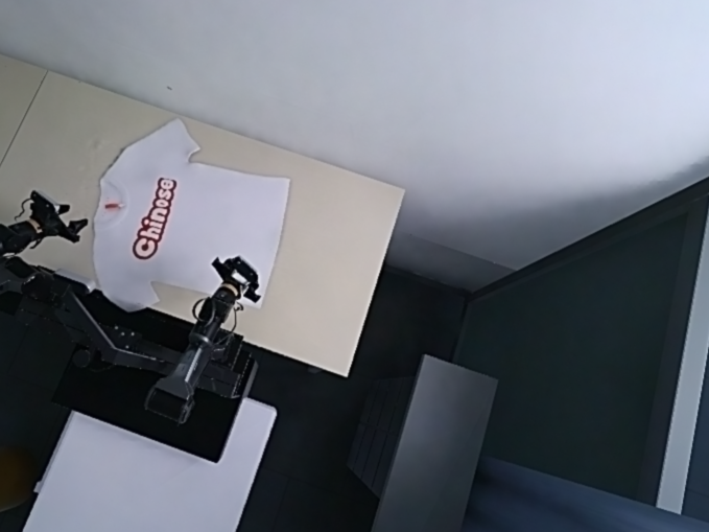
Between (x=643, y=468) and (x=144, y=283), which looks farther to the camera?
(x=144, y=283)

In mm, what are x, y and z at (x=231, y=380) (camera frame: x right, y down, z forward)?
(-417, 383, 1147)

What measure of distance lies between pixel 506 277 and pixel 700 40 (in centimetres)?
110.9

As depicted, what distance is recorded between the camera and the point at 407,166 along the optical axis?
1392 millimetres

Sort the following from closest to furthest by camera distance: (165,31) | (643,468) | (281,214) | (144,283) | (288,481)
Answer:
(643,468)
(165,31)
(144,283)
(281,214)
(288,481)

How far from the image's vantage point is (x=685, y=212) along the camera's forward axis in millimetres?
1222

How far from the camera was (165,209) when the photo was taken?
1.28 m

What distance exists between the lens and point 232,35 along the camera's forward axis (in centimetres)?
107.4

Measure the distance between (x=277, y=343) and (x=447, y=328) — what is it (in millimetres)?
1198

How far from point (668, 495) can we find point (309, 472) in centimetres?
136.9

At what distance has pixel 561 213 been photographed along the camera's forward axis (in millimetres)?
1429

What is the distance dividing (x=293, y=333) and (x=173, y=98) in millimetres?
910

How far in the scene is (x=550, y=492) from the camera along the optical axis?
1.00 m

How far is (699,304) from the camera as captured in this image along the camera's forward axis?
3.410ft

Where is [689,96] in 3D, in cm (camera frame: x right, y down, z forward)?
(63.0, -30.7, 99.7)

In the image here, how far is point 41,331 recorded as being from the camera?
5.521 ft

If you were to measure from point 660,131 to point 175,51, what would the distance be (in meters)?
1.24

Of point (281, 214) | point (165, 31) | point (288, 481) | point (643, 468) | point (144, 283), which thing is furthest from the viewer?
point (288, 481)

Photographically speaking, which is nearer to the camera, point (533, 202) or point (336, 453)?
point (533, 202)

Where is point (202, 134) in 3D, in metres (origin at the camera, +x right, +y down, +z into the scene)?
(-0.583, -0.451, 1.408)

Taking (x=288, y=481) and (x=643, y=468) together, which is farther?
(x=288, y=481)

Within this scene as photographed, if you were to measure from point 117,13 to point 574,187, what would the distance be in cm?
136.9

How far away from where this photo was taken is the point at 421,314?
7.129ft
